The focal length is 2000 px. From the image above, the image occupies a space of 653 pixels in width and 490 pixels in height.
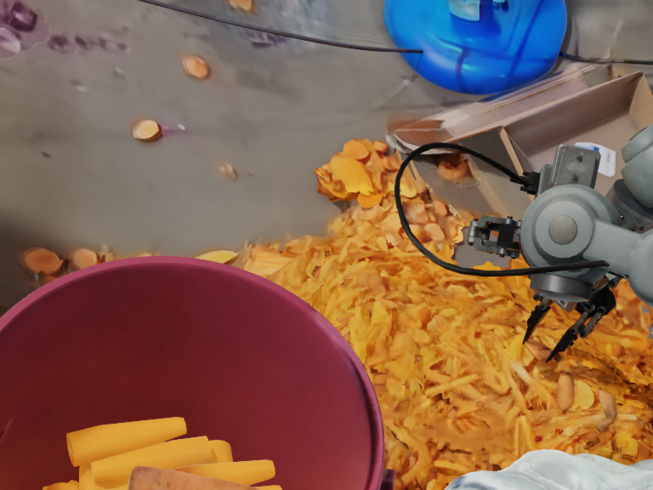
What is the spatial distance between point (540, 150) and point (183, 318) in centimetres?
87.5

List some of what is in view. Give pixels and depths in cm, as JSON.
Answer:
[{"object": "carrot offcut", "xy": [532, 346], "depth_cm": 247.6}]

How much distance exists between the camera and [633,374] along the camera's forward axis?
2739 millimetres

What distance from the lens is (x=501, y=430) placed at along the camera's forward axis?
8.105 feet

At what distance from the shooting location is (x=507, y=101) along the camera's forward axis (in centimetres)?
310.2

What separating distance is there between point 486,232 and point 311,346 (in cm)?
24.1

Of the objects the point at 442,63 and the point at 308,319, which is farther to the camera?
the point at 442,63

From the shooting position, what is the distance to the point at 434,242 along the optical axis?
2864mm

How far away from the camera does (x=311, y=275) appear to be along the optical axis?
2762 millimetres

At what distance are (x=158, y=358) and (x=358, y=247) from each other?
0.617 meters

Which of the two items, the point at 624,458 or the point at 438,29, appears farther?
the point at 438,29

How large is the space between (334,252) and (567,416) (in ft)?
1.560

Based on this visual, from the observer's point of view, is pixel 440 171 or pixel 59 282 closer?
pixel 59 282

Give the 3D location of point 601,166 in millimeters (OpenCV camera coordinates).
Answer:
(408, -117, 2973)

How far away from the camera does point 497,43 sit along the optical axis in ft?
10.179

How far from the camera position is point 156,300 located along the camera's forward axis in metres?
2.217

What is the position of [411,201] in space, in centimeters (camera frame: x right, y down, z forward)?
(12.6, -6.5, 295.6)

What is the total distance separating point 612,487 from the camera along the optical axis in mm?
1970
